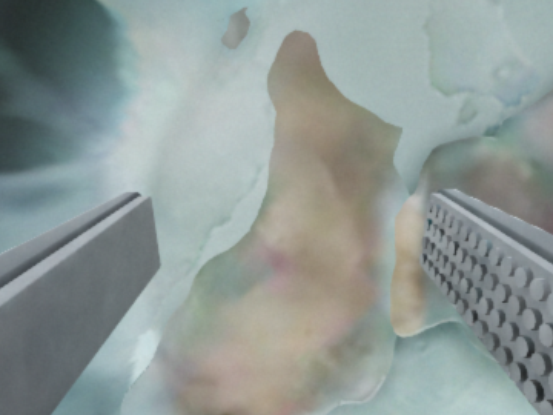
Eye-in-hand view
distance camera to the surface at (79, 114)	12.6 cm
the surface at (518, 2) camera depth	13.8 cm
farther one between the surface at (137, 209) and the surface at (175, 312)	the surface at (175, 312)
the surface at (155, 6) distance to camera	12.7 cm
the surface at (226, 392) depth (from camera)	15.1 cm
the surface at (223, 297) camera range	15.2 cm
